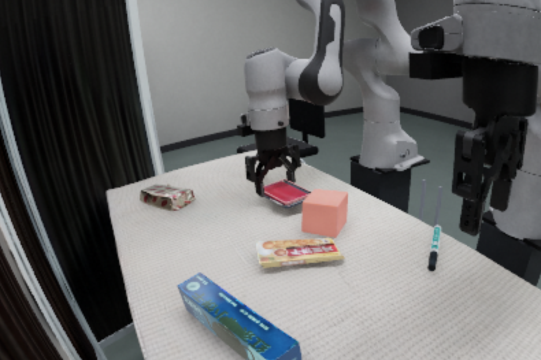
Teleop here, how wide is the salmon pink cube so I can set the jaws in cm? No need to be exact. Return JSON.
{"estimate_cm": 9}

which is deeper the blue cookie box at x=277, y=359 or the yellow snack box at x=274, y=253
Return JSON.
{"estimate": "yellow snack box"}

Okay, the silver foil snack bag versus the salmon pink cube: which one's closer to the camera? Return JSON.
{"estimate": "salmon pink cube"}

